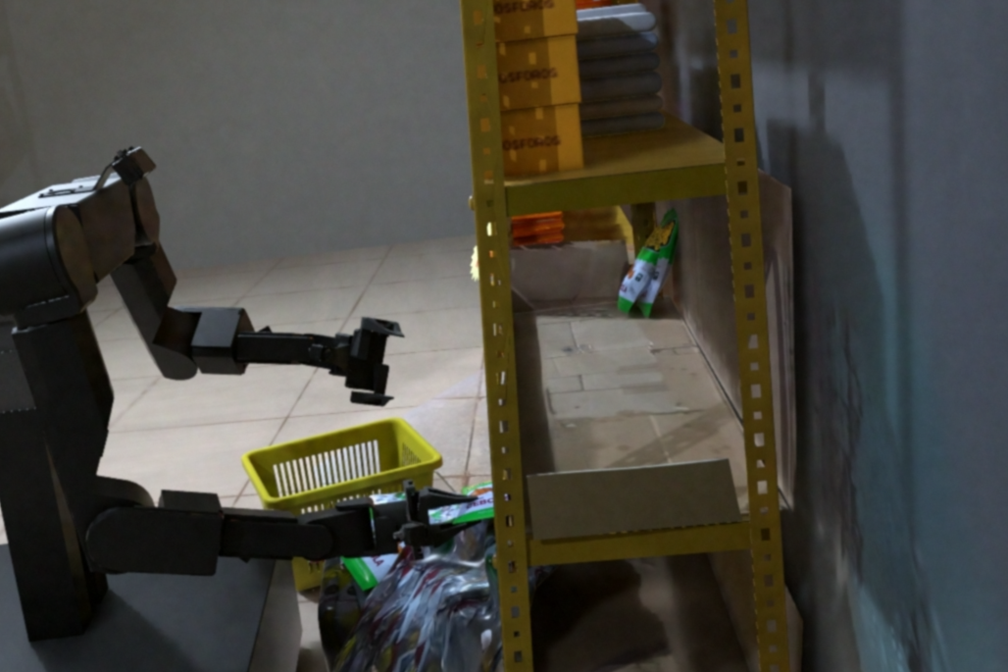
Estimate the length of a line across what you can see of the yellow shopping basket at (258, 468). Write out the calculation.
Actual size ~ 36.6 cm
Edge pixels: (253, 485), (433, 447)
Size in pixels = sqrt((433 - 253)**2 + (485 - 447)**2) = 184 px
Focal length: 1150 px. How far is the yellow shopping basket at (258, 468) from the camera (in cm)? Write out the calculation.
Distance = focal length * actual size / size in pixels = 1150 * 36.6 / 184 = 228.8 cm
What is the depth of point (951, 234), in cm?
71.0
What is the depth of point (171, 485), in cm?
288.8
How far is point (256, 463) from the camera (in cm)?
241.8
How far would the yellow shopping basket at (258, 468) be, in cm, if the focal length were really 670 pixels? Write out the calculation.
Distance = focal length * actual size / size in pixels = 670 * 36.6 / 184 = 133.3 cm
